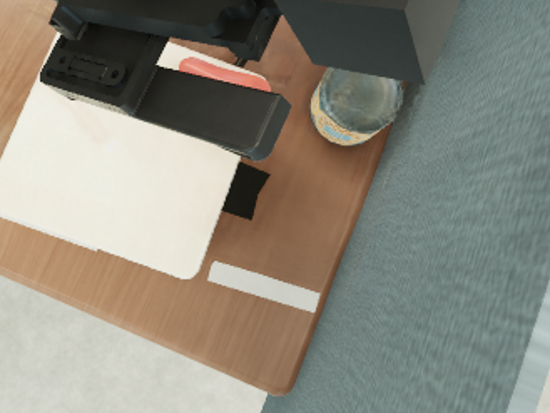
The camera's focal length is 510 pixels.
Is it the case that pixel (x=198, y=382) lies farther from the camera than pixel (x=397, y=91)? Return a boolean. Answer: True
Let me know the depth of pixel (x=193, y=328). Tell me briefly. Answer: Somewhere near 0.432 m.
What's the distance from my viewpoint to pixel (x=323, y=116)? Tell me briefly. Answer: Somewhere near 0.414 m.
Pixel (x=106, y=270) vs pixel (x=236, y=403), which is nearer the lens? Tell me briefly. Answer: Pixel (x=106, y=270), by the look of it.
Work out how far pixel (x=142, y=373) is from the camera's viewpoint. Tell me briefly. Answer: The depth is 1.069 m.
What is the true 3D distance from pixel (x=236, y=403) to pixel (x=397, y=91)? Tell me briefly. Answer: approx 0.856 m
Tell me the distance between pixel (x=142, y=373) and pixel (x=193, y=328). Tell me briefly. Answer: They're about 0.714 m apart.
Estimate the real-world distance between pixel (x=198, y=382) and pixel (x=106, y=270). Tell me briefly. Answer: About 0.719 m, straight-line.
